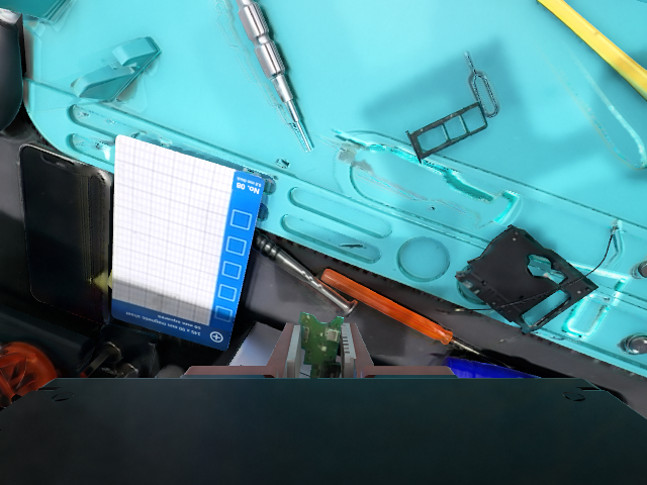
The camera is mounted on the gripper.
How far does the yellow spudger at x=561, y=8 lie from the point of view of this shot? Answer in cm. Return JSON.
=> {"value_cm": 19.6}
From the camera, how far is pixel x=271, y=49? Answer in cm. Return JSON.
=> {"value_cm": 22.6}
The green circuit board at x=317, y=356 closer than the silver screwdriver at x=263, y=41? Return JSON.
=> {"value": true}
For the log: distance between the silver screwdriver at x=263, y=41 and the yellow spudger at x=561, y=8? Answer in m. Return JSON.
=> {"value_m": 0.146}
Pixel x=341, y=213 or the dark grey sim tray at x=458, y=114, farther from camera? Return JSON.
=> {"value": "pixel x=341, y=213"}
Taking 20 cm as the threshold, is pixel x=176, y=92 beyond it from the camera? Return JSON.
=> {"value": true}
